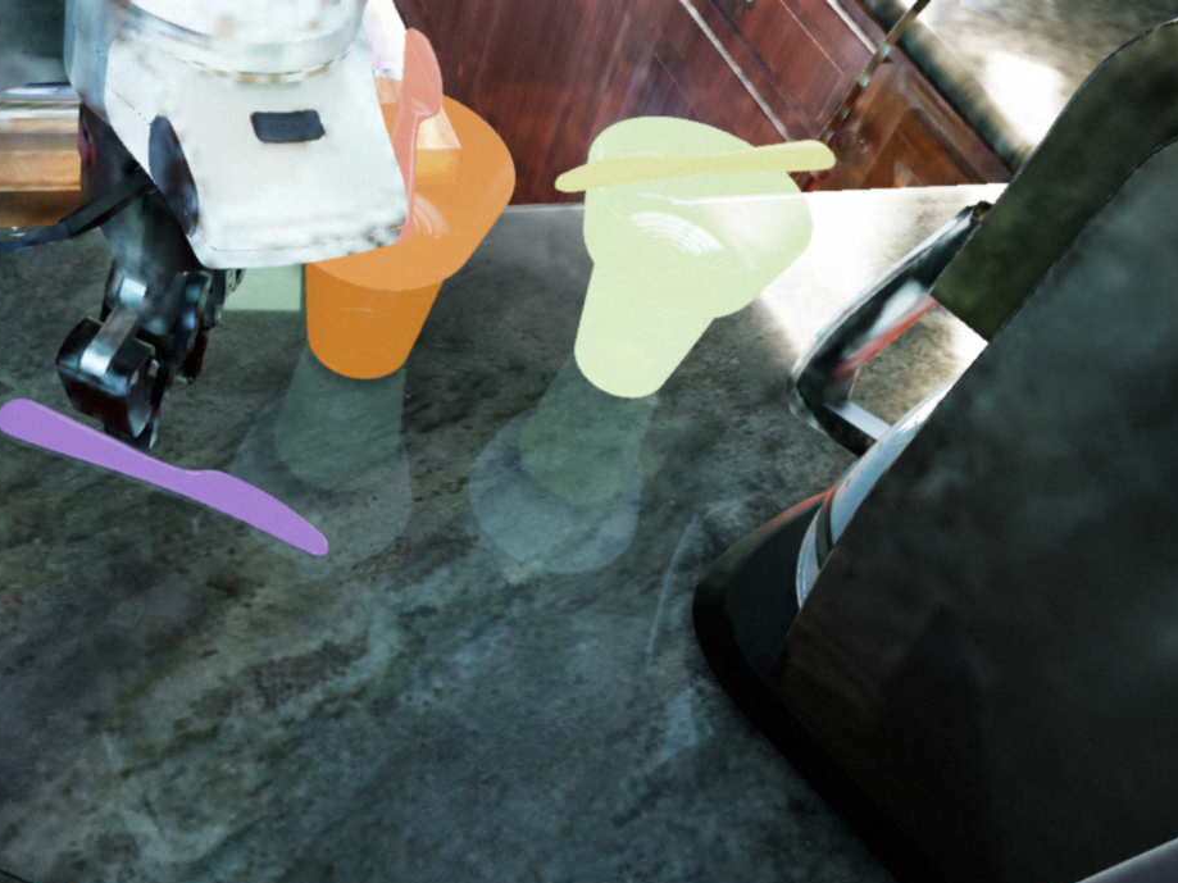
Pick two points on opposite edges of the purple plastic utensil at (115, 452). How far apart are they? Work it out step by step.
Real size ≈ 16.7 cm
Endpoints: (1, 408), (321, 534)
Size in the image = √((321 - 1)² + (534 - 408)²) = 344 px
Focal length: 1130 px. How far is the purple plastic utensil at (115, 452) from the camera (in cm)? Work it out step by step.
Distance = focal length · real size / size in the image = 1130 · 16.7 / 344 = 54.9 cm
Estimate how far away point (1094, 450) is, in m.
0.356
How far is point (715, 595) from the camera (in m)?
0.558
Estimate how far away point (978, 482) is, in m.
0.393
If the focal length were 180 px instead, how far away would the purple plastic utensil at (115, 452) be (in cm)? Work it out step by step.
Distance = focal length · real size / size in the image = 180 · 16.7 / 344 = 8.7 cm
